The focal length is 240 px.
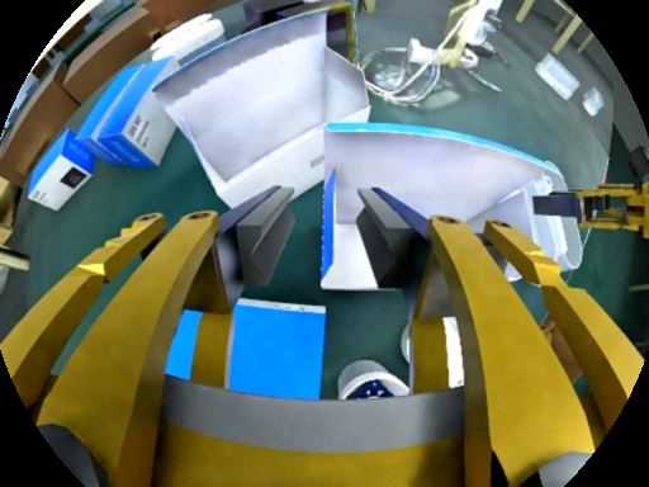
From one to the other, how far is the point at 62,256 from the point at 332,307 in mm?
625

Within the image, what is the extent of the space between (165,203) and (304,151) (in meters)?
0.26

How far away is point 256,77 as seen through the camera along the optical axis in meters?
0.20

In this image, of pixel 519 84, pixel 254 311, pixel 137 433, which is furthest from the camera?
pixel 519 84

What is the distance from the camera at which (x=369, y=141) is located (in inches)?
5.46

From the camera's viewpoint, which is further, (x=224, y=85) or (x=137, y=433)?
(x=224, y=85)

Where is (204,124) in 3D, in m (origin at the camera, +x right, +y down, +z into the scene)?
(-0.130, -0.129, 0.210)

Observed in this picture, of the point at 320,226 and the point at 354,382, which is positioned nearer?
the point at 354,382

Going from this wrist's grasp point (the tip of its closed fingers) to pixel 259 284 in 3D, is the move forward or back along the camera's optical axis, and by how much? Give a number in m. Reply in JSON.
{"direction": "back", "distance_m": 0.058}

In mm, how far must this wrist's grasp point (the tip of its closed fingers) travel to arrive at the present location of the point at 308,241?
180

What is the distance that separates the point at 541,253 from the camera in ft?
0.12

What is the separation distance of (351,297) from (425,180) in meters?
0.17

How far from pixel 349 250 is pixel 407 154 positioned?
169 mm

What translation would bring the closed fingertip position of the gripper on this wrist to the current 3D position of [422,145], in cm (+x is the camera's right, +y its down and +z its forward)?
(6.5, -4.4, 0.9)

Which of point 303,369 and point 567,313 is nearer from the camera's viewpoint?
point 567,313

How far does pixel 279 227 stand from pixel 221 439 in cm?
9.3

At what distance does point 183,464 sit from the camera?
0.01 metres

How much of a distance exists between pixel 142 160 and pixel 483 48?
891 millimetres

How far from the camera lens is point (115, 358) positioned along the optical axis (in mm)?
13

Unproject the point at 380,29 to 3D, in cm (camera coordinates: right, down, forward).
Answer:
(15.0, -56.6, 42.8)

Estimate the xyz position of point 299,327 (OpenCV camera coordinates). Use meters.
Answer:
(-0.020, 0.067, 0.178)

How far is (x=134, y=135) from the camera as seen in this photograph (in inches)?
10.18

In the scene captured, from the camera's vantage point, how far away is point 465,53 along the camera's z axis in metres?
0.40

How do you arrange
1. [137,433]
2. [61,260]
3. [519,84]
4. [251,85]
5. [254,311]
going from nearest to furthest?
1. [137,433]
2. [254,311]
3. [251,85]
4. [61,260]
5. [519,84]

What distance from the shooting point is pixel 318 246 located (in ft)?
1.00

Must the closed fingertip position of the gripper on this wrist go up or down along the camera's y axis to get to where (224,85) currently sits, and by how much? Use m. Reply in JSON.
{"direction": "up", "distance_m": 0.136}

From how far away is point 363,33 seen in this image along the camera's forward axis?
420 mm
